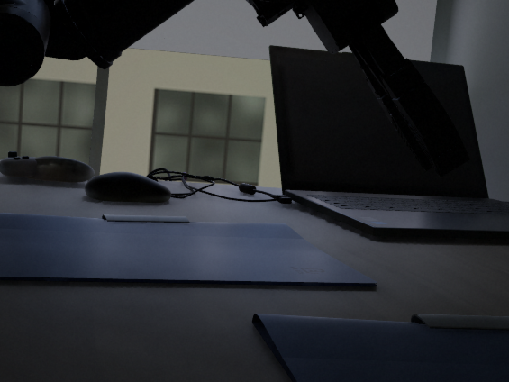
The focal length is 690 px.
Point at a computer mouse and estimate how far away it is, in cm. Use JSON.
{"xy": [142, 186], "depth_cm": 89.2}
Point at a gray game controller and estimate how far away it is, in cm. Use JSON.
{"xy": [13, 163], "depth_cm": 99.0}
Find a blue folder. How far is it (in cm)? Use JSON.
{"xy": [164, 260], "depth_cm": 57.3}
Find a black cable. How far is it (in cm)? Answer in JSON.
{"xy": [247, 189], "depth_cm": 105.0}
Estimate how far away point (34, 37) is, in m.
0.649
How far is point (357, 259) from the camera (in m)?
0.659
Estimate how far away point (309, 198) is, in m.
0.932
